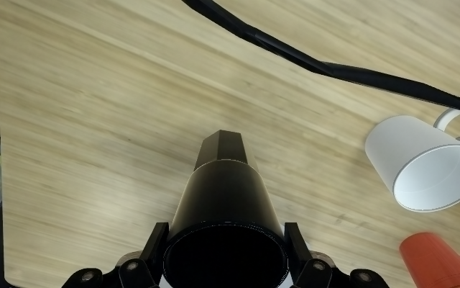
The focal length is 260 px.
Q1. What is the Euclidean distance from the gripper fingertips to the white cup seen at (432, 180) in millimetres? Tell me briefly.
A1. 227 millimeters away.

